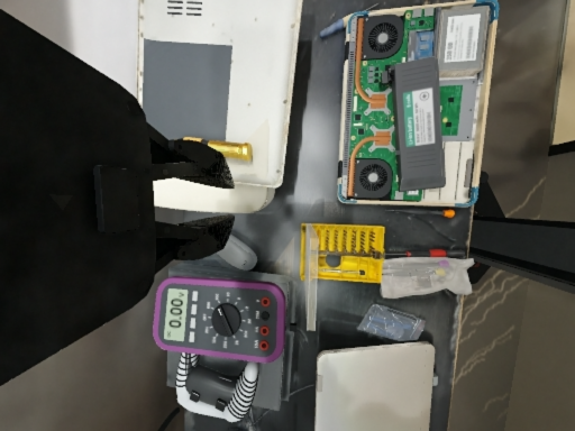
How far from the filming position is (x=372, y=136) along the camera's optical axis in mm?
297

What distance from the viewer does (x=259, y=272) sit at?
36.7 centimetres

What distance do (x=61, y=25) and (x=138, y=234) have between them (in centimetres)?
30.9

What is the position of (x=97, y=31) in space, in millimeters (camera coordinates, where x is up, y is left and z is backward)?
(225, 233, -204)

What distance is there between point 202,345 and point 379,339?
0.347 meters

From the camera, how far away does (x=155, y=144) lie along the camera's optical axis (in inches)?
3.58

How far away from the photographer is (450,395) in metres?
0.332

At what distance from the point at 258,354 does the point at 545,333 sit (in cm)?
160.1

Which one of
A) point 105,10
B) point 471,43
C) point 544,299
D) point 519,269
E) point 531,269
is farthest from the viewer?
point 544,299

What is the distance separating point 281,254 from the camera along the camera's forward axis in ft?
1.175

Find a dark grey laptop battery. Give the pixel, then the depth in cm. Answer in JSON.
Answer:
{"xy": [411, 133], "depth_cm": 27.8}

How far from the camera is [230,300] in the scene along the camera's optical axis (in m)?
0.304

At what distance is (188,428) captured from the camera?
0.418 m

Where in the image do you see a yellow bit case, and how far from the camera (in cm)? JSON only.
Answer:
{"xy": [325, 240], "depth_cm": 33.2}

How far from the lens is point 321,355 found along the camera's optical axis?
29.2 cm

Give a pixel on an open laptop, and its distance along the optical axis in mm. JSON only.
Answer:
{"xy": [371, 172], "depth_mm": 304}

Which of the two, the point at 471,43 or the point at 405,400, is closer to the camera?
the point at 471,43

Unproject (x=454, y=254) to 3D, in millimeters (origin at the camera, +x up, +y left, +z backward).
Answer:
(-71, -306, -305)

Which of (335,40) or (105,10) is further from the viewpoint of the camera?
(335,40)

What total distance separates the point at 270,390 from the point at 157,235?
1.427 ft
